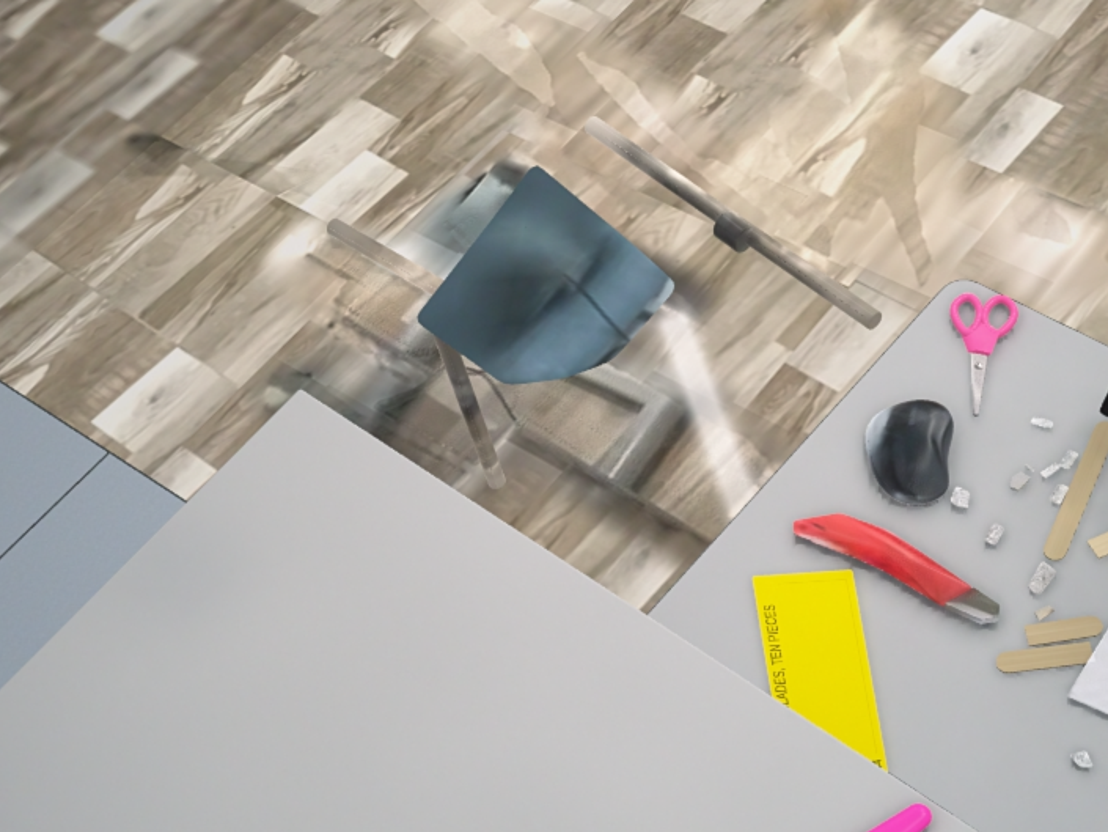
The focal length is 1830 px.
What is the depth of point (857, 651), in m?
1.501
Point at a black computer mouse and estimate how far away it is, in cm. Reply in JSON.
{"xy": [896, 464], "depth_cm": 157.8}
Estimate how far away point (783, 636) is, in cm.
152.1
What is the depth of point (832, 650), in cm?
150.6
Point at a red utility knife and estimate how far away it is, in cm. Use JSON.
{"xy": [972, 600], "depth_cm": 150.2}
